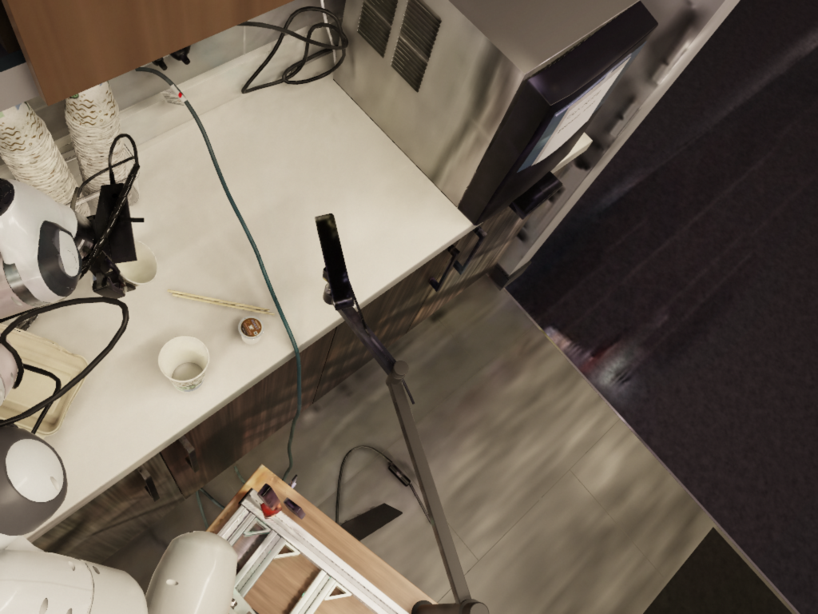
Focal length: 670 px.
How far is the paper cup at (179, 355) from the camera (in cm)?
131.4
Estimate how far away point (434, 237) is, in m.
1.571
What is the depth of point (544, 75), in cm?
123.1
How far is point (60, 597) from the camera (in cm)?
69.1
